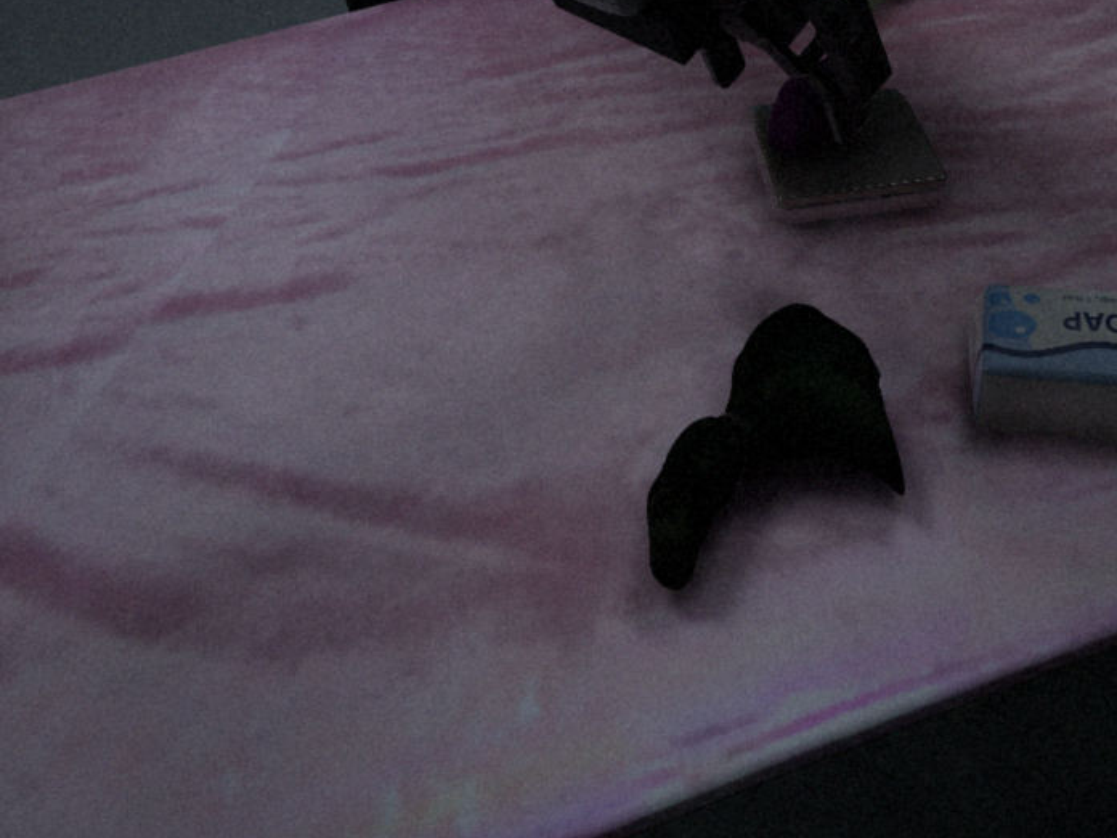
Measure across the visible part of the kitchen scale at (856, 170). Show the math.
Real size ≈ 10.2 cm
Edge pixels: (759, 166), (930, 144)
Apparent size = √((930 − 759)² + (166 − 144)²) = 172 px
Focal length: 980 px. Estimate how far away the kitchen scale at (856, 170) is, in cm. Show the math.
Depth = focal length × real size / apparent size = 980 × 10.2 / 172 = 58.1 cm
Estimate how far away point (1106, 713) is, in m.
1.09
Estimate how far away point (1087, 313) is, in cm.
45.9
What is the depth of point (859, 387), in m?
0.43
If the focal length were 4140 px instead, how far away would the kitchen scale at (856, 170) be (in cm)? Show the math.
Depth = focal length × real size / apparent size = 4140 × 10.2 / 172 = 245.5 cm
